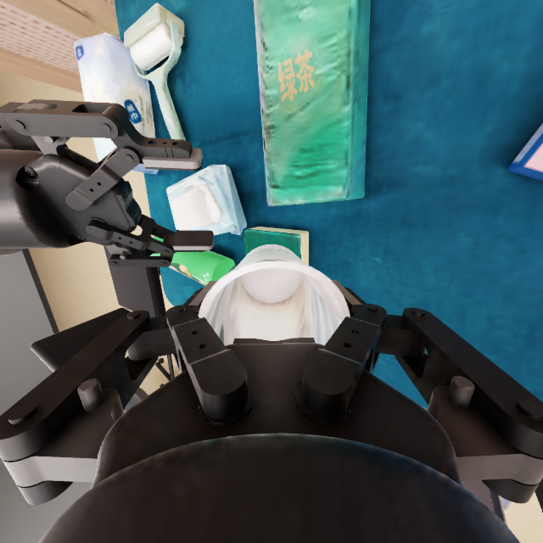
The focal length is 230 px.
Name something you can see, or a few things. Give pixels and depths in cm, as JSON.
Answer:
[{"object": "light blue wipes pack", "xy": [192, 203], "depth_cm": 41.2}, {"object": "light green lint roller", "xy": [155, 47], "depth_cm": 37.4}, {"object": "green box", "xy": [330, 52], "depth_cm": 20.5}]

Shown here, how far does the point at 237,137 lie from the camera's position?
1.260 feet

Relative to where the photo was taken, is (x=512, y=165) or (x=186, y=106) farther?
(x=186, y=106)

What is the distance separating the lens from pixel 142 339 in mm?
100

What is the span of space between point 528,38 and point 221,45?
1.217 feet

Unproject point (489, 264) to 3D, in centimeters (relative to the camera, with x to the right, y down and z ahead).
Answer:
(25.1, -0.8, 26.2)

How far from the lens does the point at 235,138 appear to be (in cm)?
38.7

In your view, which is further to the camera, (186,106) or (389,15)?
(186,106)

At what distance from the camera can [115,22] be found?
0.580m

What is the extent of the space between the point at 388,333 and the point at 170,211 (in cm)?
54.6

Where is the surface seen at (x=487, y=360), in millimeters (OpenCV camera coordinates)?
(69, 28, 73)

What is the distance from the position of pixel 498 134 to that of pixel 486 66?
65 mm

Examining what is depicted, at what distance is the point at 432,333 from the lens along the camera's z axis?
87 mm

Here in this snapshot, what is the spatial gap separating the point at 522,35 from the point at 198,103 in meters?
0.419

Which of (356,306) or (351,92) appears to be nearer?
(356,306)

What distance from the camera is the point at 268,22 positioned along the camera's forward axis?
22.5 cm

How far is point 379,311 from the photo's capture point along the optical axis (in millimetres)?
103

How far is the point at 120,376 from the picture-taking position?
3.26 inches
